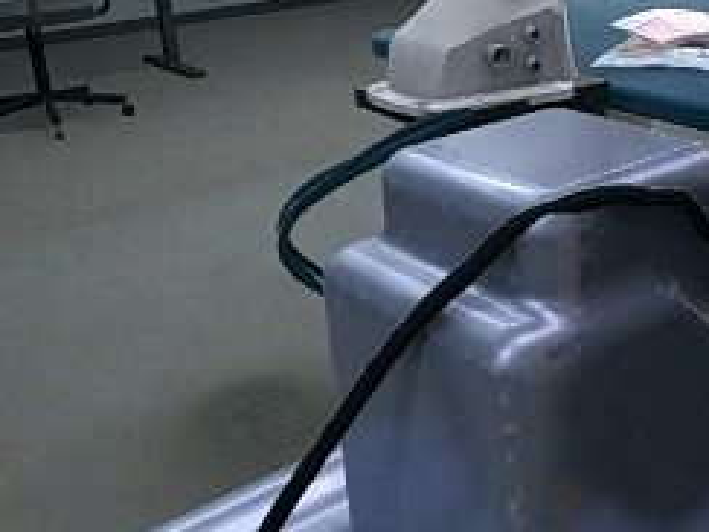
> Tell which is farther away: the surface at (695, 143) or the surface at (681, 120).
the surface at (681, 120)
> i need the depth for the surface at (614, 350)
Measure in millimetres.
641 mm
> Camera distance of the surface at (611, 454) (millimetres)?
671 mm
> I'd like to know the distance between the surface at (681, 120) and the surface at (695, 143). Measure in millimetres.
258 mm
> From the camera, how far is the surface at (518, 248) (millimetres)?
631 mm
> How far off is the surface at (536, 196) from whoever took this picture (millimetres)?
630 mm
